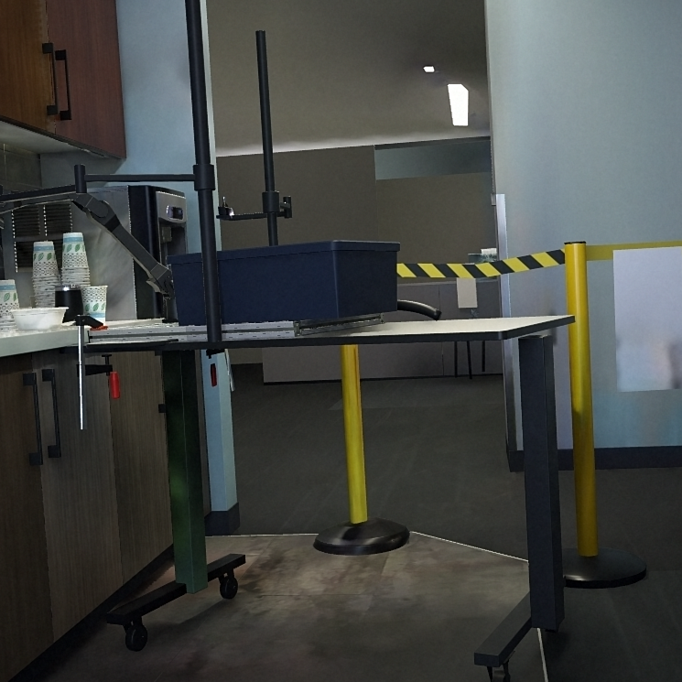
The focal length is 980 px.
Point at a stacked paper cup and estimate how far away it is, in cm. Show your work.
Location: (73, 249)
Opposite edges: (73, 232), (75, 269)
Span in the image = sqrt((75 - 73)**2 + (269 - 232)**2) = 37 px
Actual span ~ 11.8 cm
Depth = focal length * actual span / span in the image = 980 * 11.8 / 37 = 312.5 cm
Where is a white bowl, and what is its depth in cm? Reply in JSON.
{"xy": [40, 317], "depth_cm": 259.1}
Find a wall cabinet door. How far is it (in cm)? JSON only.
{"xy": [8, 64], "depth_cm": 279.5}
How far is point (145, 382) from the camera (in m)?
3.106
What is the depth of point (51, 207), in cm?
326.0
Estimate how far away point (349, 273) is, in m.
2.228
